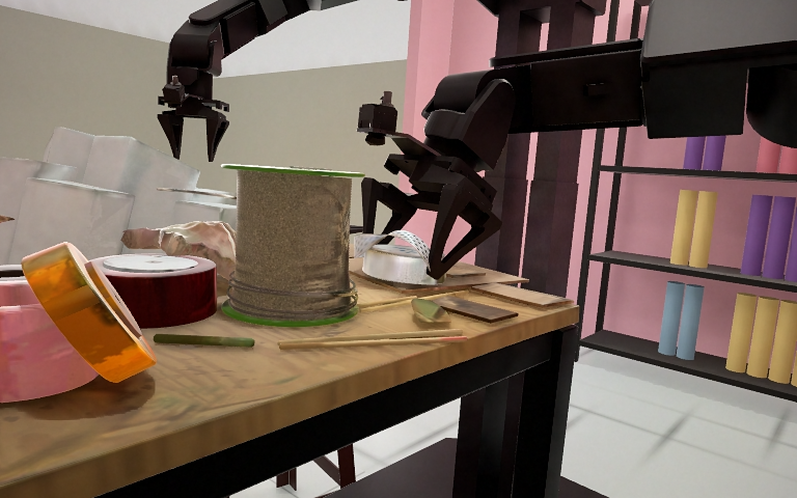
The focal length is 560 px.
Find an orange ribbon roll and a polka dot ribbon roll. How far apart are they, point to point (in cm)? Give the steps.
Orange ribbon roll: at (83, 307), depth ≈ 22.2 cm
Polka dot ribbon roll: at (403, 264), depth ≈ 49.1 cm
Gap in the image plane ≈ 12.9 cm
Depth gap = 49.1 - 22.2 = 26.9 cm
Straight-line distance = sqrt(gap in the image plane^2 + depth gap^2) = sqrt(12.9^2 + 26.9^2) = 29.8 cm
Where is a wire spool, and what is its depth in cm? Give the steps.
Pixel: (312, 282)
Edge pixels: (256, 324), (261, 166)
Size in the image = sqrt((261 - 256)^2 + (324 - 166)^2) = 158 px
Actual size ≈ 10.3 cm
Depth = focal length * actual size / size in the image = 560 * 10.3 / 158 = 36.5 cm
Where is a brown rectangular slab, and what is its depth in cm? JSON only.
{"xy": [486, 314], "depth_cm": 41.4}
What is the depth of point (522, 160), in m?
0.97
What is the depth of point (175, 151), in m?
0.96
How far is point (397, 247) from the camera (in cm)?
54.4
